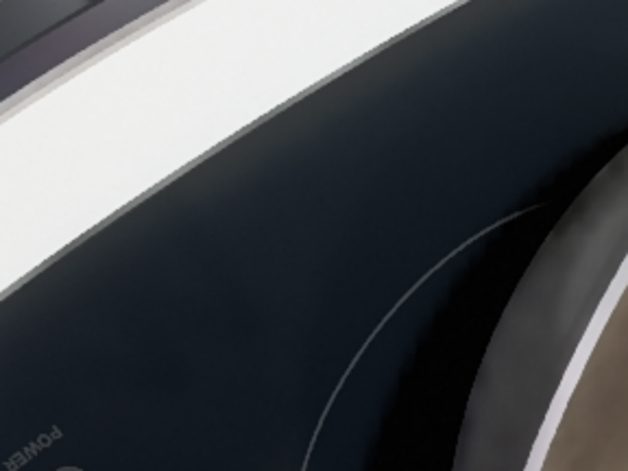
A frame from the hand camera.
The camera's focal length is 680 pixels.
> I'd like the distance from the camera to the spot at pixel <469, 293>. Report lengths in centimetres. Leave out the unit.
17.8
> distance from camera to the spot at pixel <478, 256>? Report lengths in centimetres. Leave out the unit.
17.6
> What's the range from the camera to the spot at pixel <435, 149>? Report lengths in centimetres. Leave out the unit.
16.1
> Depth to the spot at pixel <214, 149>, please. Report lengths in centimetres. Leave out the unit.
14.1
